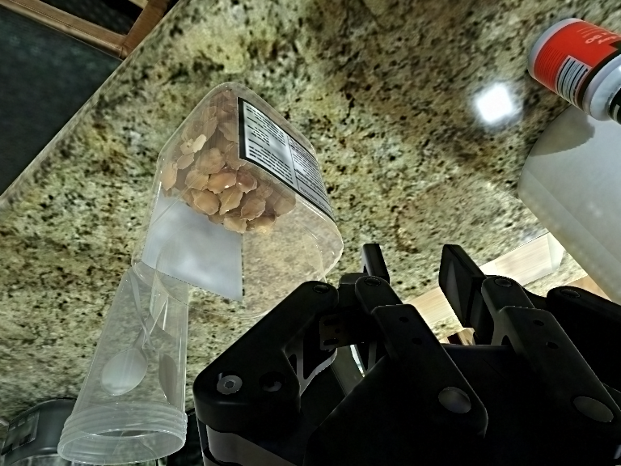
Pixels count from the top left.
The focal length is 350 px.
Depth-wise, the bottle at pixel [592, 74] or the clear container at pixel [207, 222]: which comes first? -> clear container
Can you estimate how far the clear container at pixel [207, 222] is from the bottle at pixel [592, 74] (m)? -> 0.287
depth of the spot at [66, 328]
Report lengths in m. -> 0.482
Depth reading at the spot at [392, 322] (m)? -> 0.092
Okay, how far behind the spot at [290, 52] does the spot at [507, 201] sit (m)? -> 0.164
